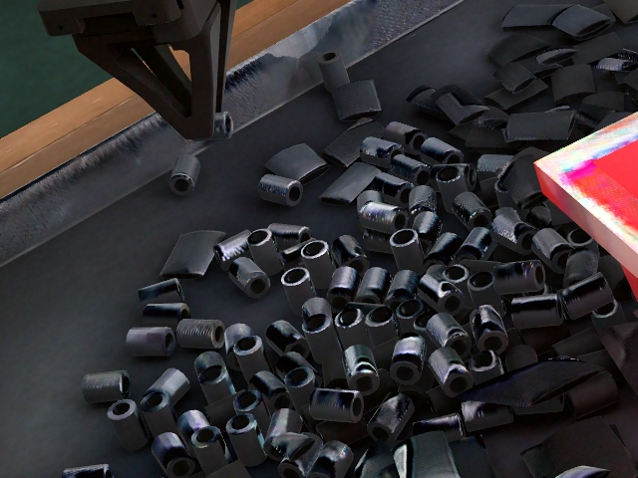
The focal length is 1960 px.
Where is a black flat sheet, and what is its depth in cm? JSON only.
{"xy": [526, 386], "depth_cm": 76.1}
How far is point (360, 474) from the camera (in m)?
0.762
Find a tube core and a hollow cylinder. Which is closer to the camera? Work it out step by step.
Tube core: at (437, 297), depth ~ 81.2 cm
Hollow cylinder: at (221, 127), depth ~ 92.8 cm
Compare the depths: 81.2 < 92.8
Closer: tube core
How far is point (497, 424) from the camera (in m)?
0.769
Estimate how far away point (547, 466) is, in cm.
74.1
